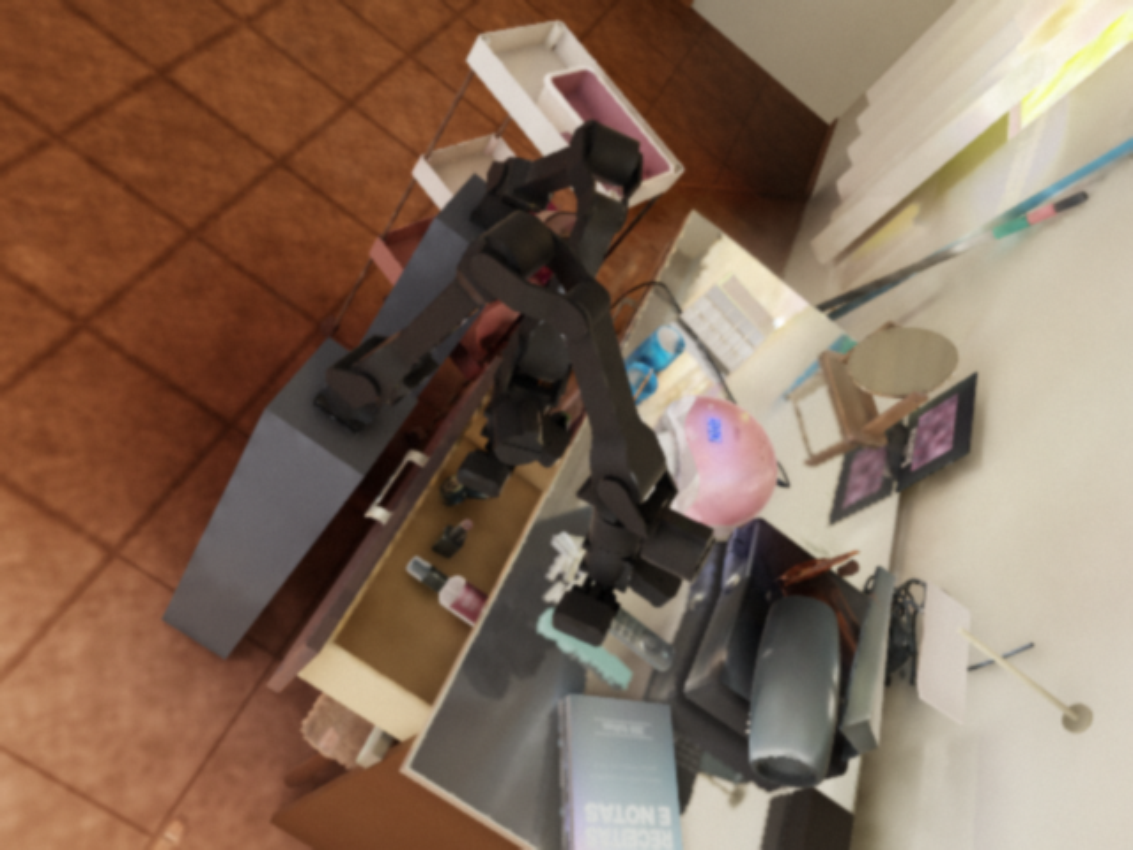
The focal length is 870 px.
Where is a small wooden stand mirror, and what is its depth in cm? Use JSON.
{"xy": [894, 358], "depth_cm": 153.7}
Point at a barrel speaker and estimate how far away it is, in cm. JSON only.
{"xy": [806, 625], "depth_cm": 105.4}
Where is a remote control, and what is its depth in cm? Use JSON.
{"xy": [629, 636], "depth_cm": 105.9}
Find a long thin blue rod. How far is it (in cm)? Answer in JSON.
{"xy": [1043, 197], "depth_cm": 177.0}
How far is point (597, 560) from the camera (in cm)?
95.7
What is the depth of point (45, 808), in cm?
141.7
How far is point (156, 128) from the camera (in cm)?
216.0
